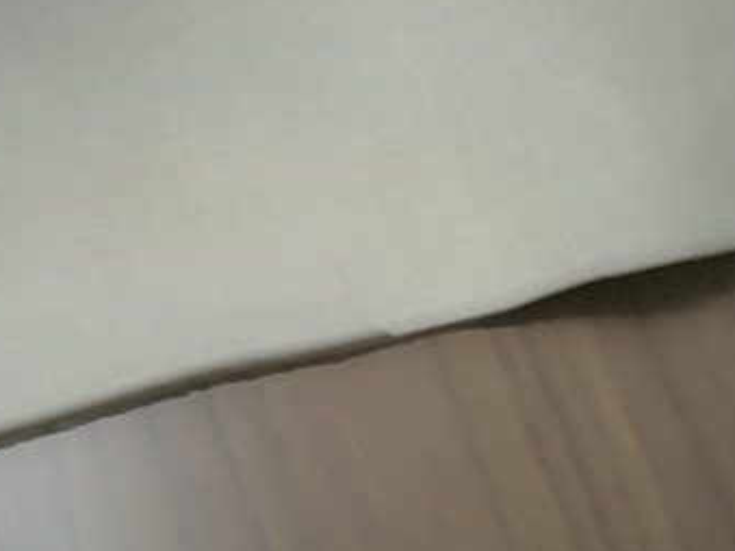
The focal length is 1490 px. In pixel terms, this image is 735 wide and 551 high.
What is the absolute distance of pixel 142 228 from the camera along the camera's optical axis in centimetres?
22.7

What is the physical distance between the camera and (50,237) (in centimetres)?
22.5

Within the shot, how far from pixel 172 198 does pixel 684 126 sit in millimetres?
78

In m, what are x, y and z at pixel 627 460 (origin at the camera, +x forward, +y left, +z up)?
(0.217, -0.037, -0.027)

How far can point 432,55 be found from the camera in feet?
0.769

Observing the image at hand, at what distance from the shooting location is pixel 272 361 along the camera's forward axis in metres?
0.219

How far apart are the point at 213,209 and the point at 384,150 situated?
28 millimetres

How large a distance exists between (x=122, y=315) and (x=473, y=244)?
2.12 inches

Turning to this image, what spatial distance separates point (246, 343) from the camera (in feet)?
0.717

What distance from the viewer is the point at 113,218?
0.227 meters

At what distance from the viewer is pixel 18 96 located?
0.773 feet

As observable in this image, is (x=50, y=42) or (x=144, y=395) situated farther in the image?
(x=50, y=42)

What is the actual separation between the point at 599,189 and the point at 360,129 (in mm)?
38

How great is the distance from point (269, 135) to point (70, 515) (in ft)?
0.219

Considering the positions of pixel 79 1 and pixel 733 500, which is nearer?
pixel 733 500

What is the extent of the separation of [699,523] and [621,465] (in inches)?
0.52

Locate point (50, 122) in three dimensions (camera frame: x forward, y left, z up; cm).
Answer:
(23.4, 5.0, 2.4)

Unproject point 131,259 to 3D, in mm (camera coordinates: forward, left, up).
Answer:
(224, 36, 2)

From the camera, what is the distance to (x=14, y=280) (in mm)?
221

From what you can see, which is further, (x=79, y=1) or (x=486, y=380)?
(x=79, y=1)

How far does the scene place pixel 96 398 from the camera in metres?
0.214
